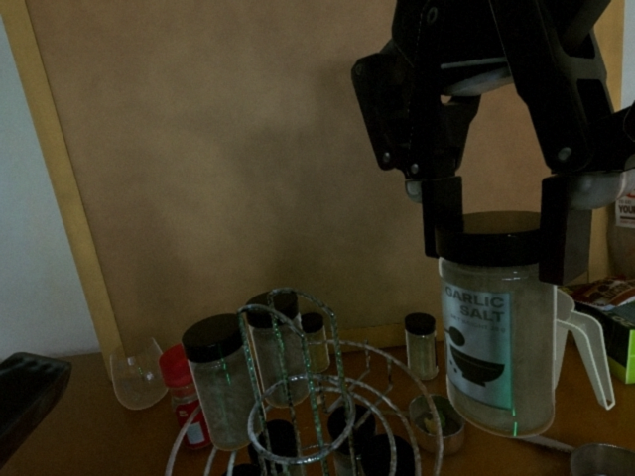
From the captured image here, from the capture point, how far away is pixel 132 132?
1.564 ft

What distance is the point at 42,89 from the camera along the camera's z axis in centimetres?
46.6

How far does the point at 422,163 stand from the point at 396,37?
57 millimetres

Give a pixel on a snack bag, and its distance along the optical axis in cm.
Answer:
(622, 294), 39.2 cm

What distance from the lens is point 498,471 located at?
31.3 centimetres

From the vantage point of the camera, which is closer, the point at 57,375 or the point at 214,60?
the point at 57,375

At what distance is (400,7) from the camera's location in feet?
0.42

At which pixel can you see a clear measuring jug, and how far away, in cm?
(597, 366), 34.5 cm

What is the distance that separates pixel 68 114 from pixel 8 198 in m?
0.31

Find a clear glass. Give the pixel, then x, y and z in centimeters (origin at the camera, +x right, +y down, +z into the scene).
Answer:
(135, 378), at (-27.5, 21.2, 44.9)

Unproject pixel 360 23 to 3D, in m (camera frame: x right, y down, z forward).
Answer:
(0.064, -0.319, 0.442)

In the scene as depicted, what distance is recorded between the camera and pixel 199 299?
1.728ft

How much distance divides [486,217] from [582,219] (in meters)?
0.03

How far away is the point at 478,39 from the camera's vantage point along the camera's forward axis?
0.10 meters

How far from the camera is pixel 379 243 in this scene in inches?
19.75

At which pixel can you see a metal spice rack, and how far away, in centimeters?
(306, 356), 16.1 centimeters

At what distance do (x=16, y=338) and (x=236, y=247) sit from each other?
2.115 ft

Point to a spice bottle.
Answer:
(506,393)

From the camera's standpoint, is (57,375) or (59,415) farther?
(59,415)

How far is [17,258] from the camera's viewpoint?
0.65 meters

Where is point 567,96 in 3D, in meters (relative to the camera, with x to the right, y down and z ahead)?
(0.072, -0.041, 0.085)

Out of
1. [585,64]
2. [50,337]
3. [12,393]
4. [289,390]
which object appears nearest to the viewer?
[585,64]
